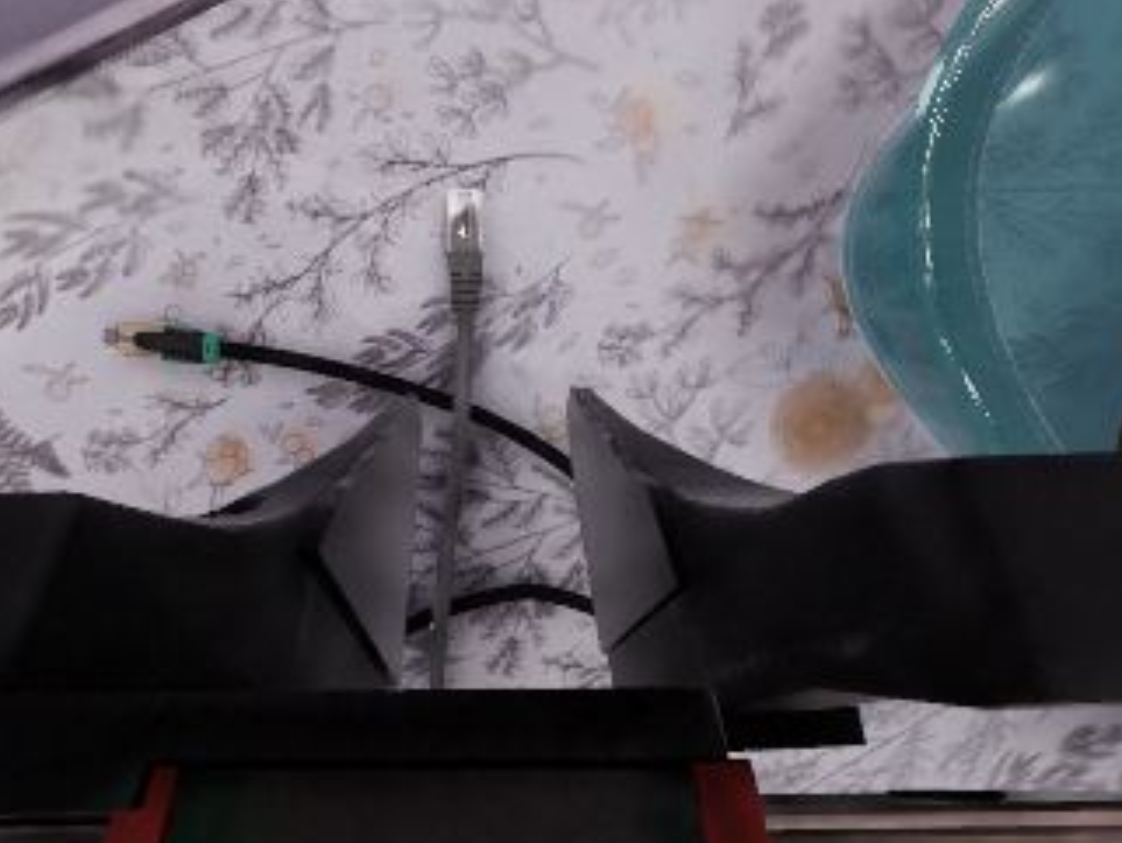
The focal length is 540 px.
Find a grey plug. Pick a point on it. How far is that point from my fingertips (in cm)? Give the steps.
Where the fingertips would meet: pixel (491, 372), depth: about 14.0 cm
Grey plug: pixel (470, 243), depth: about 19.3 cm
Ahead = object depth - fingertip depth = 19.3 - 14.0 = 5.3 cm
Right of the fingertips: about -0.7 cm
Down from the fingertips: about -5.4 cm
Distance = sqrt(ahead^2 + right^2 + down^2) = sqrt(5.3^2 + (-0.7)^2 + (-5.4)^2) = 7.6 cm
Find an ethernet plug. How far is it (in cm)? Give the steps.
Position in the image: (183, 351)
Edge pixels: (101, 337), (219, 348)
Apparent size = sqrt((219 - 101)^2 + (348 - 337)^2) = 119 px
Physical size: about 4.1 cm
Distance from the camera = focal length * physical size / apparent size = 540 * 4.1 / 119 = 18.6 cm
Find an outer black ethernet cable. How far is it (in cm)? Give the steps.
Position in the image: (249, 355)
Edge pixels: (220, 345), (453, 400)
Apparent size = sqrt((453 - 220)^2 + (400 - 345)^2) = 239 px
Physical size: about 8.6 cm
Distance from the camera = focal length * physical size / apparent size = 540 * 8.6 / 239 = 19.4 cm
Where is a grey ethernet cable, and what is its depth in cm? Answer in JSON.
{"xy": [463, 390], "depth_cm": 19.6}
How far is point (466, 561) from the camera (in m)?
0.21
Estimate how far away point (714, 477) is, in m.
0.08
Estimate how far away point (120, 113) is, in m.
0.19
